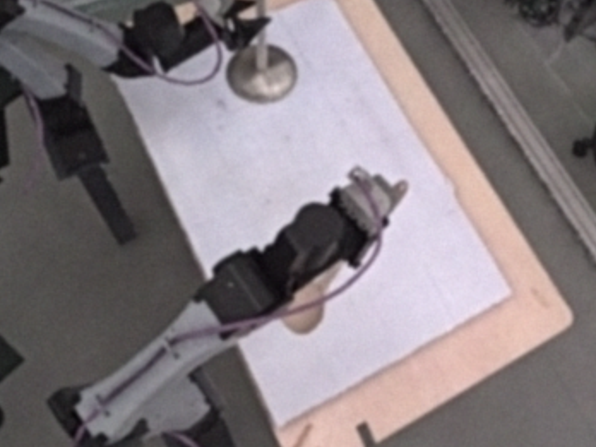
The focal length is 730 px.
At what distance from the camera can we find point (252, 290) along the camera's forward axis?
852 millimetres

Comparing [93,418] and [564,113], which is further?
[564,113]

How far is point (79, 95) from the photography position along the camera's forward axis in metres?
1.383

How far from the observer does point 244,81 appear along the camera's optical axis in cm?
152.7

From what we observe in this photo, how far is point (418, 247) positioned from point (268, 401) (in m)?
0.392

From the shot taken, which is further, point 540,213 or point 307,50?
point 540,213

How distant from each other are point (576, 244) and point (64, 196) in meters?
1.468

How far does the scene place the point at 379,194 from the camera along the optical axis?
34.39 inches

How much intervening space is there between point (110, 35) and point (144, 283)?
965 millimetres

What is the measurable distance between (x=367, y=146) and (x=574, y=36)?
125.7 centimetres

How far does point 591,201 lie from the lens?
2158 millimetres

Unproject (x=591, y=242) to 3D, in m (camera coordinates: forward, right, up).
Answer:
(2.080, 0.864, -0.059)

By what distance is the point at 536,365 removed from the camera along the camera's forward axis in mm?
1992

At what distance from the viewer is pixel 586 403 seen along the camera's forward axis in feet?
6.422

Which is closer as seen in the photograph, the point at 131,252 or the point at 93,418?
the point at 93,418

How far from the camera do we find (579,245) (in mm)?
2109

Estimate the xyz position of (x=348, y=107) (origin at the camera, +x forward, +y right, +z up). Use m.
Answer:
(1.527, 0.107, 0.246)
